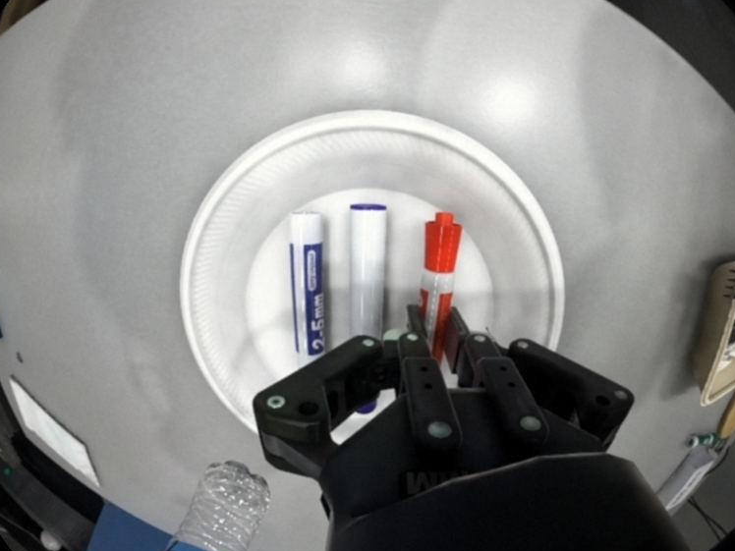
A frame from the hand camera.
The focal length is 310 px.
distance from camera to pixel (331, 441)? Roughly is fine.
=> 3 in
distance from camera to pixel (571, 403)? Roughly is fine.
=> 4 in
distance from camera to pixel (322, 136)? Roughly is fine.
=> 5 in
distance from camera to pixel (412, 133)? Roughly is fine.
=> 5 in
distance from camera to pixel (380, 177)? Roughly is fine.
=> 6 in
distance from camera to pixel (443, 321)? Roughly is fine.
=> 6 in
